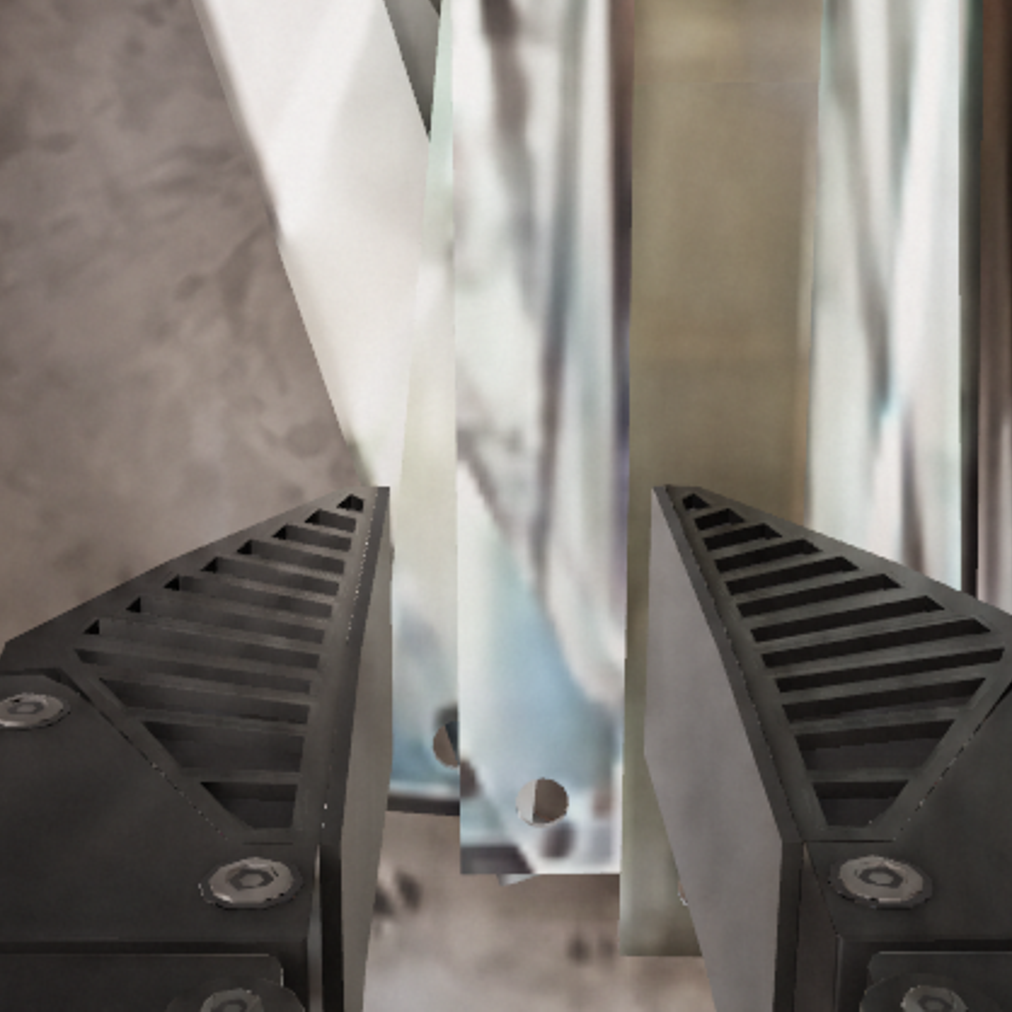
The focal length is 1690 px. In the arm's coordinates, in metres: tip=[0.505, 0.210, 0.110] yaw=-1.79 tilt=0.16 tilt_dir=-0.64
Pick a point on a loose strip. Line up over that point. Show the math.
Loose strip: at (553, 516)
Where the gripper would land: (496, 572)
Error right in the image: about 0.006 m
Error up in the image: about 0.006 m
Image right, in the arm's axes = (cos(yaw), sin(yaw)) = (cos(-1.79), sin(-1.79)) = (-0.217, -0.976)
Image up, in the arm's axes = (-sin(yaw), cos(yaw)) = (0.976, -0.217)
Move = error right * image right + error up * image up = 0.006 * (-0.217, -0.976) + 0.006 * (0.976, -0.217) = (0.005, -0.007) m
New position = tip + move = (0.505, 0.210) + (0.005, -0.007) = (0.510, 0.203) m
Length of the move = sqrt(0.005^2 + (-0.007)^2) = 0.009 m
Already lined up (within 0.02 m)? 0.009 < 0.02, so yes
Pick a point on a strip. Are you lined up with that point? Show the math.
Strip: at (311, 156)
Where the gripper would land: (496, 572)
Error right in the image: about -0.020 m
Error up in the image: about 0.045 m
Image right, in the arm's axes = (cos(yaw), sin(yaw)) = (cos(-1.79), sin(-1.79)) = (-0.217, -0.976)
Image up, in the arm's axes = (-sin(yaw), cos(yaw)) = (0.976, -0.217)
Move = error right * image right + error up * image up = -0.020 * (-0.217, -0.976) + 0.045 * (0.976, -0.217) = (0.048, 0.010) m
New position = tip + move = (0.505, 0.210) + (0.048, 0.010) = (0.553, 0.220) m
Length of the move = sqrt(0.048^2 + 0.010^2) = 0.049 m
Lined up (within 0.02 m)? 0.049 >= 0.02, so no
